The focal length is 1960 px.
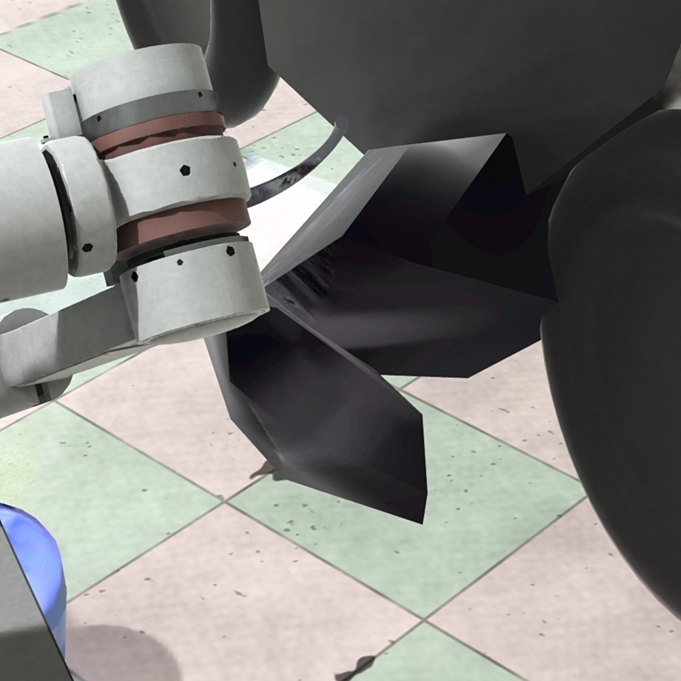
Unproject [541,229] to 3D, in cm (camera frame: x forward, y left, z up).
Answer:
(197.6, -20.3, 11.2)

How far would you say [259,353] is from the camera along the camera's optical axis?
6.077ft

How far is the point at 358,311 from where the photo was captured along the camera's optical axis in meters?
1.94

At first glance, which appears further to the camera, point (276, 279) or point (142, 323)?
point (276, 279)

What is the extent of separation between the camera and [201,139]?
1162mm

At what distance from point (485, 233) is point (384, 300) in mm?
118

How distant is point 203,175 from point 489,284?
2.606ft

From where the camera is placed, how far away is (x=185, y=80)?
3.846 ft

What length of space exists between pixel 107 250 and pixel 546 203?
0.90 metres

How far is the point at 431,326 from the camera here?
201.1 centimetres

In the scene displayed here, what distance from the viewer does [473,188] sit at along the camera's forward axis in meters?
1.90

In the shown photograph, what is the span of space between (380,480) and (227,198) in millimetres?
823

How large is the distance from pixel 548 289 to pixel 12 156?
36.84 inches

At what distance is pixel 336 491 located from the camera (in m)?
1.97

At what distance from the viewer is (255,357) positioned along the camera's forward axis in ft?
6.08

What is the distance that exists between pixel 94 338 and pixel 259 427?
2.196 feet

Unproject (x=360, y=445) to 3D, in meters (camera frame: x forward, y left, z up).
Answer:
(1.922, -0.019, -0.103)

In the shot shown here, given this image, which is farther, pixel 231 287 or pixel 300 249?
pixel 300 249

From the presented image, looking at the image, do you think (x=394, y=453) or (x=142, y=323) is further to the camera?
(x=394, y=453)

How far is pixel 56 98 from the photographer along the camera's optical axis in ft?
3.87

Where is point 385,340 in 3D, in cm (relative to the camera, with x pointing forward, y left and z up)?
(203.2, -4.7, 0.0)
